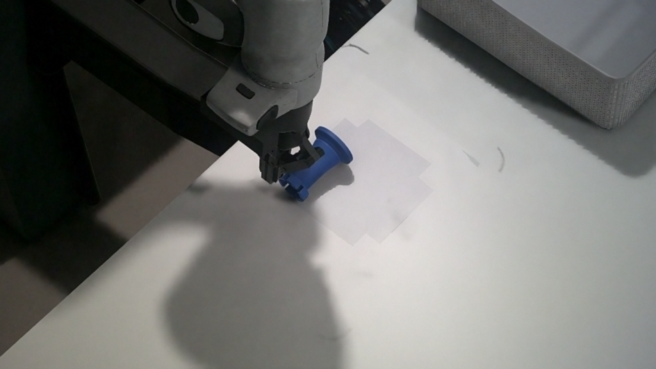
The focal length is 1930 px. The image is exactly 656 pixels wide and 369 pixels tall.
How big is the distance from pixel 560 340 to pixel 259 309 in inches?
13.59

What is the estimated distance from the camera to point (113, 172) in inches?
127.03

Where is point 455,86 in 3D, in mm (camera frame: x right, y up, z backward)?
(156, 120, -2368)

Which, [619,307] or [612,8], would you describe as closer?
[619,307]

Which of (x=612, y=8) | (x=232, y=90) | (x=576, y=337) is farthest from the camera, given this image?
(x=612, y=8)

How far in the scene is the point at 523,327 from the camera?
2191mm

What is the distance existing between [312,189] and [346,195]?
42mm

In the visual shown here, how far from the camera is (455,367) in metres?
2.169

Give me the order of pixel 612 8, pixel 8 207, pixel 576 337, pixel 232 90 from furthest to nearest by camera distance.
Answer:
pixel 8 207 → pixel 612 8 → pixel 576 337 → pixel 232 90

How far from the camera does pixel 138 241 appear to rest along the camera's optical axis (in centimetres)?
227.6

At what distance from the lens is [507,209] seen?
2273mm

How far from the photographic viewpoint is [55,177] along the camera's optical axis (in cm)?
309.6

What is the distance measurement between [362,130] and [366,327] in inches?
10.58

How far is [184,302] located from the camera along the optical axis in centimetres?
223.0

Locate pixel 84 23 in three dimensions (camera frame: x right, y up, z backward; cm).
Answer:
(-33.9, 22.4, -268.8)

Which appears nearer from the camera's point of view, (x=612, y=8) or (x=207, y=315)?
(x=207, y=315)

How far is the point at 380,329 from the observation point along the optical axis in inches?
86.56

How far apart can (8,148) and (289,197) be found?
786 mm

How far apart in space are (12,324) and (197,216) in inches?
35.01

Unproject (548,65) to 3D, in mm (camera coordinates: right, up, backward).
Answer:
(263, 142, -2301)

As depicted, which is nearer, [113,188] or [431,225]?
[431,225]

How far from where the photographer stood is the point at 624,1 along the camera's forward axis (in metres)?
2.418

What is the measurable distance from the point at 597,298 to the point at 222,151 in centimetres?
68.7
